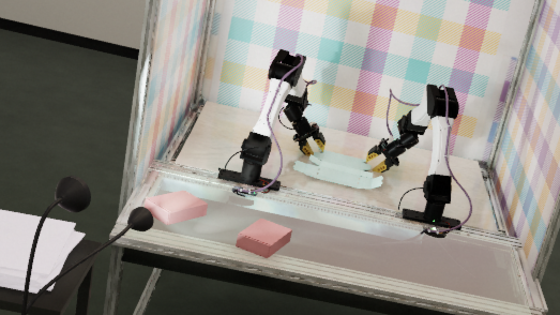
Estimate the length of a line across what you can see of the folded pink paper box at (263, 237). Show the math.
Real size ~ 12.3 cm
Edges: (243, 230), (283, 245)
Size in the image = sqrt((283 - 243)**2 + (245 - 230)**2) = 43 px
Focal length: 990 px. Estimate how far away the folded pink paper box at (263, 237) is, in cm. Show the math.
Depth = focal length * real size / size in the image = 990 * 12.3 / 43 = 283.2 cm
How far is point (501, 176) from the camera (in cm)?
389.5
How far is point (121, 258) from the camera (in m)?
2.758
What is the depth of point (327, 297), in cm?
284.8
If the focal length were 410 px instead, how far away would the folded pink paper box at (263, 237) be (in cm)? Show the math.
Depth = focal length * real size / size in the image = 410 * 12.3 / 43 = 117.3 cm
